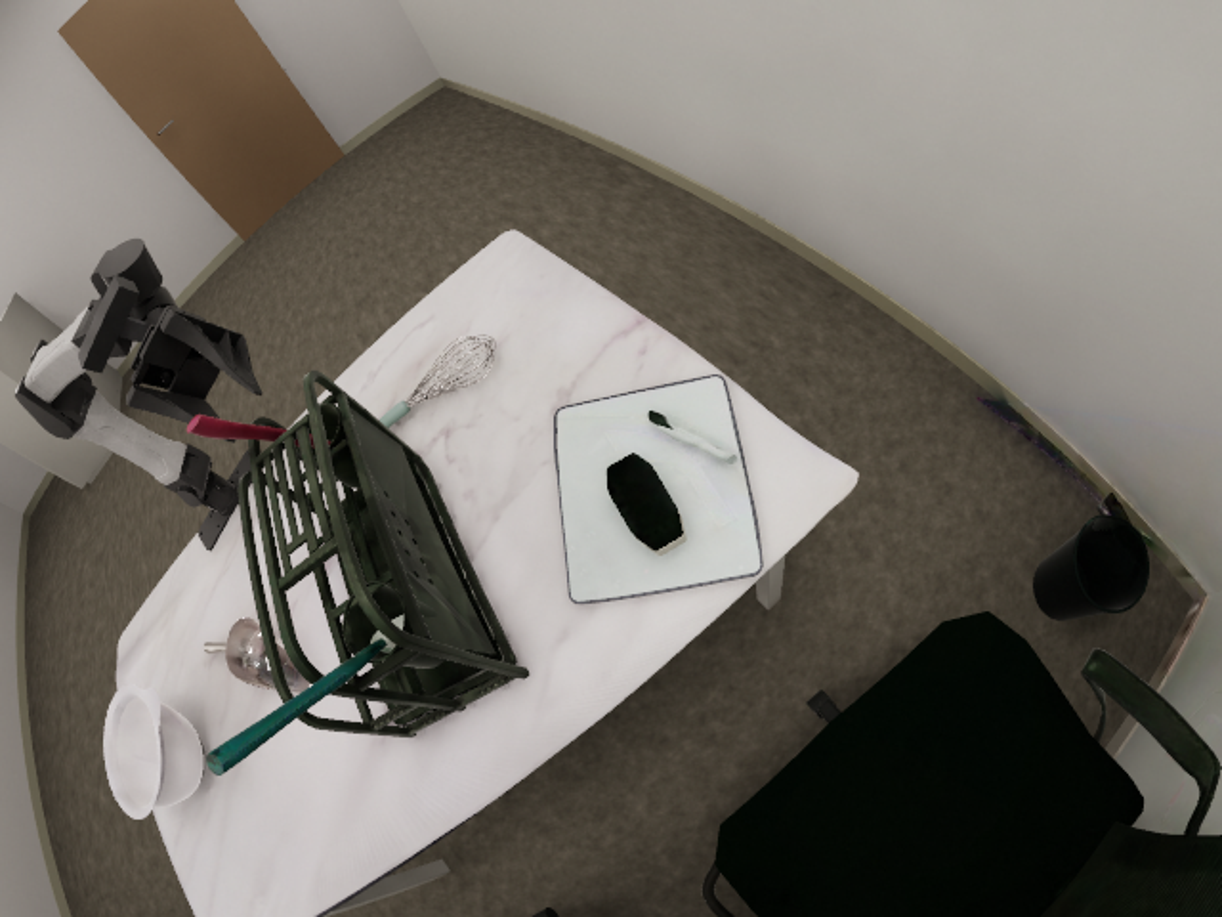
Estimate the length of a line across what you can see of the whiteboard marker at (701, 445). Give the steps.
Actual size ~ 11.9 cm
Opposite edges: (647, 415), (734, 464)
Size in the image = sqrt((734 - 647)**2 + (464 - 415)**2) = 100 px
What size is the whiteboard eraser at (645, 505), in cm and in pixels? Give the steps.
Actual size ~ 11.9 cm
Opposite edges: (619, 460), (671, 549)
Size in the image = sqrt((671 - 619)**2 + (549 - 460)**2) = 103 px
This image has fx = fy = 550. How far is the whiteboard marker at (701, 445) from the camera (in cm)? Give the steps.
Distance from the camera = focal length * actual size / size in the image = 550 * 11.9 / 100 = 65.5 cm
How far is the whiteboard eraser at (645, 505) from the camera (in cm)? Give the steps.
Distance from the camera = focal length * actual size / size in the image = 550 * 11.9 / 103 = 63.5 cm
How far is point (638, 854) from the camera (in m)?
1.024
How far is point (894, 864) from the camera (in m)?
0.557
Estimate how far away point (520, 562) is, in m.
0.641
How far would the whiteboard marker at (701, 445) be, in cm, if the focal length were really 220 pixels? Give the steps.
Distance from the camera = focal length * actual size / size in the image = 220 * 11.9 / 100 = 26.2 cm
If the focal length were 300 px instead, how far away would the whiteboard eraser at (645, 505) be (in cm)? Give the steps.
Distance from the camera = focal length * actual size / size in the image = 300 * 11.9 / 103 = 34.7 cm
